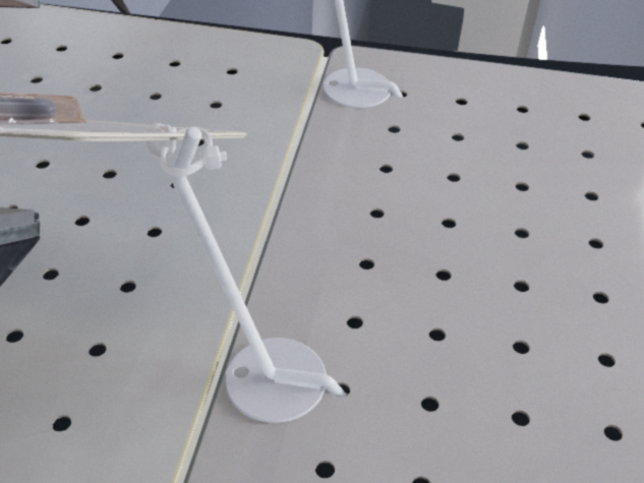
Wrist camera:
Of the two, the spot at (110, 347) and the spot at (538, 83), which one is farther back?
The spot at (538, 83).
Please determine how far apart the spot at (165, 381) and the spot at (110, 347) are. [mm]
About 24mm.
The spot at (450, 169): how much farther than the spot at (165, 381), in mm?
About 82mm.
